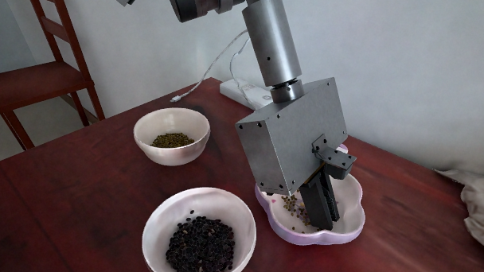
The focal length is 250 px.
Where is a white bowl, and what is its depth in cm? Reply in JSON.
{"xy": [165, 250], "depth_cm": 29.5}
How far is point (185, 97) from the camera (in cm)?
61.5
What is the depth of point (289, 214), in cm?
35.9
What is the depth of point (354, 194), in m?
0.368
